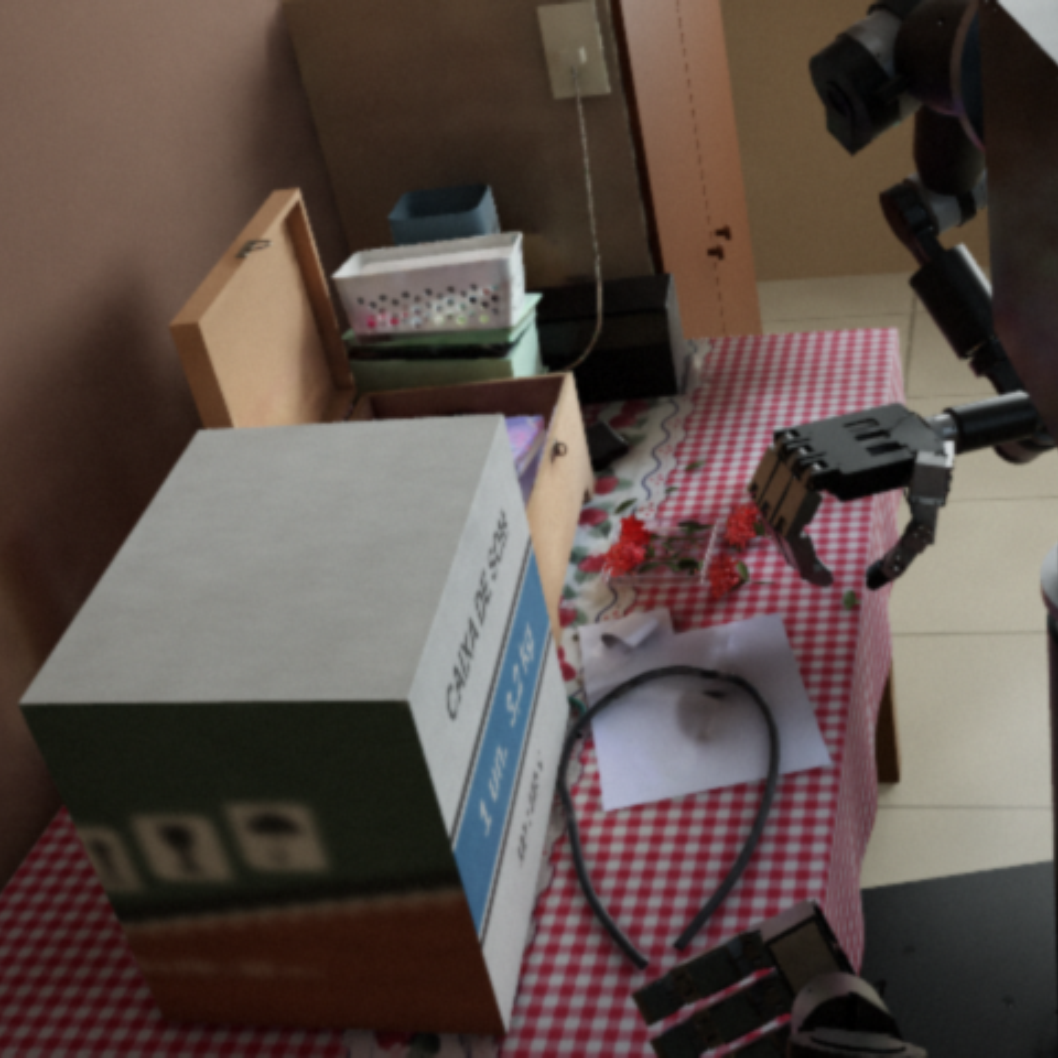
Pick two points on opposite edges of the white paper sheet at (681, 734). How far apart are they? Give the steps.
Actual span ≈ 16.4 cm
Edge pixels: (595, 752), (764, 717)
Span in the image = sqrt((764 - 595)^2 + (752 - 717)^2) = 173 px
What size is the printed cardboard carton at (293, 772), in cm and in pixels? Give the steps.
Actual span ≈ 50.8 cm
Edge pixels: (293, 425), (293, 1026)
Span in the image = 1026 - 425 = 601 px
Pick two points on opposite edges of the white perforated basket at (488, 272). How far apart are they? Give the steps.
Actual span ≈ 21.9 cm
Edge pixels: (341, 300), (524, 278)
Span in the image = sqrt((524 - 341)^2 + (300 - 278)^2) = 184 px
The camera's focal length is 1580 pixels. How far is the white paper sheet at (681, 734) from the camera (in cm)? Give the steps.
Distance = focal length * actual span / span in the image = 1580 * 16.4 / 173 = 149.8 cm
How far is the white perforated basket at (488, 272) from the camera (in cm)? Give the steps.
Distance = focal length * actual span / span in the image = 1580 * 21.9 / 184 = 188.1 cm
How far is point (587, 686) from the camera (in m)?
1.581
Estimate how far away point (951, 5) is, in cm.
131.5
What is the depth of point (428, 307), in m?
1.851
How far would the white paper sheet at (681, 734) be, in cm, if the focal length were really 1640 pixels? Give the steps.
Distance = focal length * actual span / span in the image = 1640 * 16.4 / 173 = 155.5 cm
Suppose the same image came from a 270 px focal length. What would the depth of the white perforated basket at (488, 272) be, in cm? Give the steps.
Distance = focal length * actual span / span in the image = 270 * 21.9 / 184 = 32.1 cm
